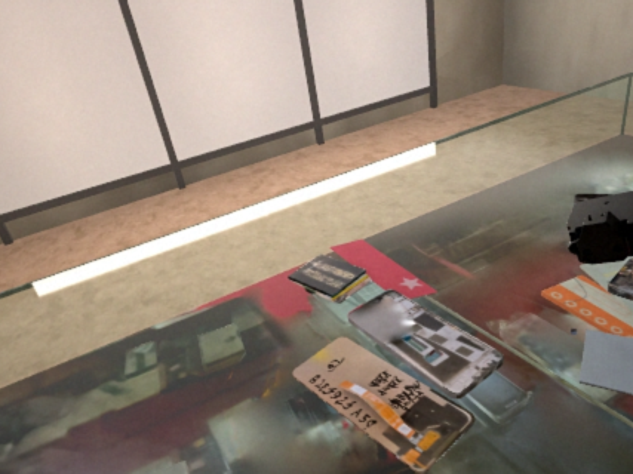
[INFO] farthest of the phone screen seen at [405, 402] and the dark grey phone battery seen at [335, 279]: The dark grey phone battery.
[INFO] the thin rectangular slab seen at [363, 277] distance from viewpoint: 55.9 cm.
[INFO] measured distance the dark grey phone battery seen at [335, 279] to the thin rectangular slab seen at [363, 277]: 3.3 cm.
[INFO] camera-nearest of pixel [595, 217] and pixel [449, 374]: Pixel [595, 217].
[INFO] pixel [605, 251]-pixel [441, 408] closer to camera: Pixel [605, 251].
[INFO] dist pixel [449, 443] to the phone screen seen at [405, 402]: 5.0 cm.
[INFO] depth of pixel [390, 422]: 37.2 cm.
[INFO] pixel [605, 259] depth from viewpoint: 32.5 cm.
